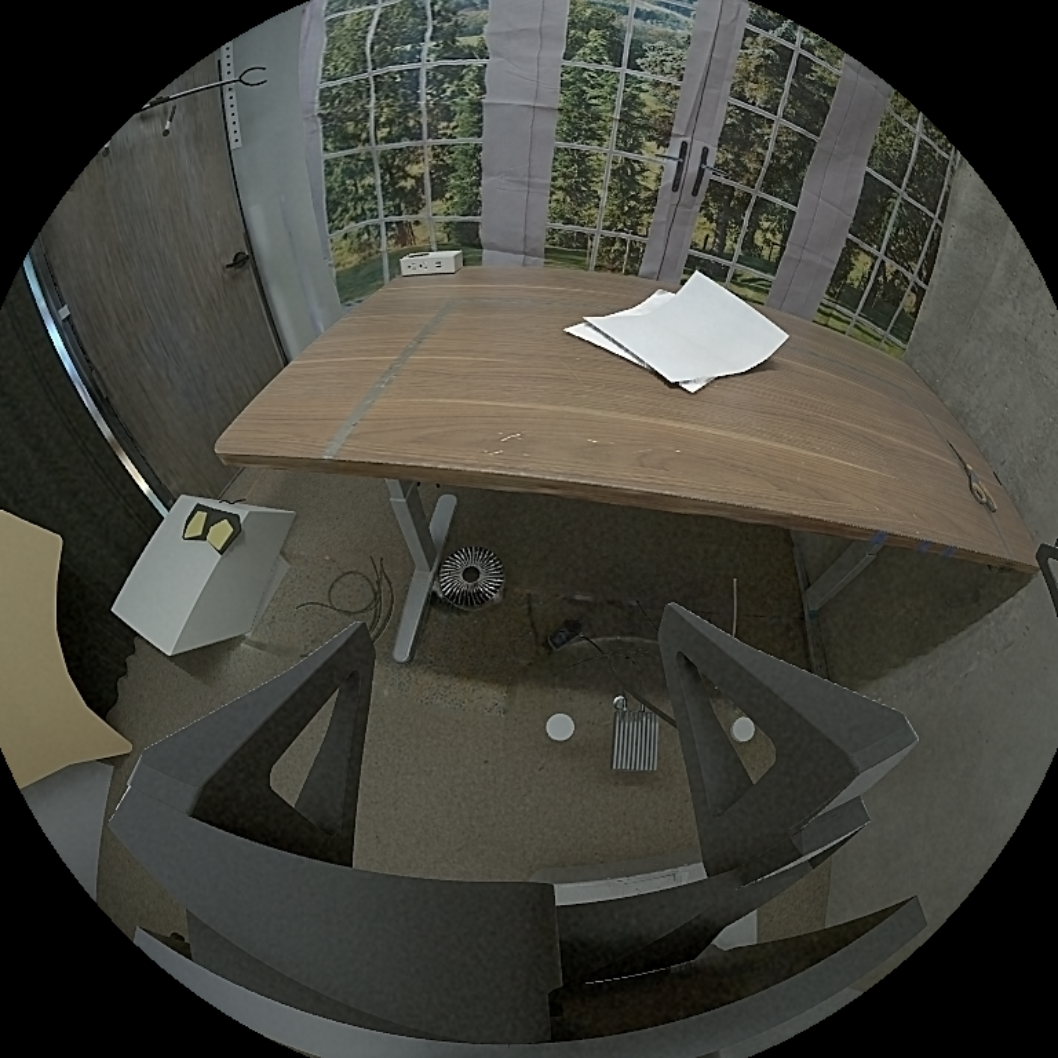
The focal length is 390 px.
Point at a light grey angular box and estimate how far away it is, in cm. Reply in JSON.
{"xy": [193, 583], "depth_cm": 91.0}
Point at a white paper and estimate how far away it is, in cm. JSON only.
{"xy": [701, 309], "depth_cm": 56.9}
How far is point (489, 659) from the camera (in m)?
1.12
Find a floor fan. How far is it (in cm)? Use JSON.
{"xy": [463, 583], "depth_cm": 118.4}
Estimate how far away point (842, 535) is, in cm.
34.7
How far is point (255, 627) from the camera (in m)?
1.14
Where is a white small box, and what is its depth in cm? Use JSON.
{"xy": [420, 263], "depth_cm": 76.3}
